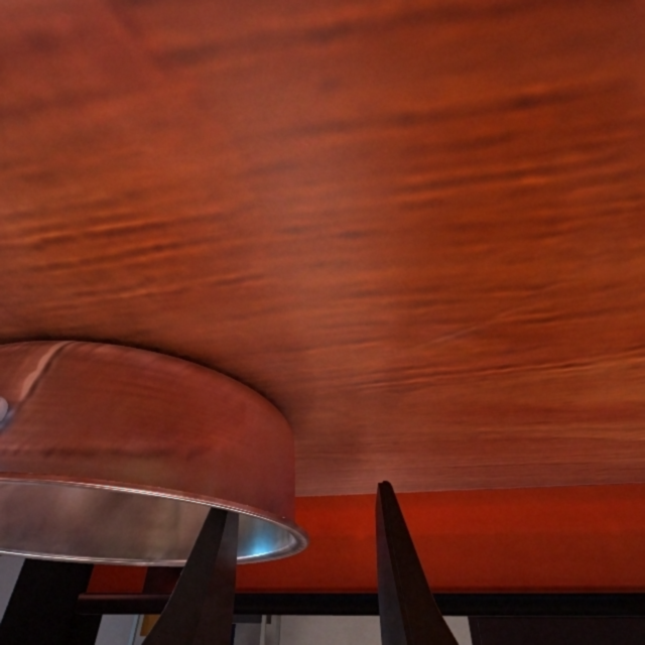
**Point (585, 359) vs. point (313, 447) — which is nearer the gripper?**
point (313, 447)

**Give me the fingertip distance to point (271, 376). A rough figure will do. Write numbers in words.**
three centimetres

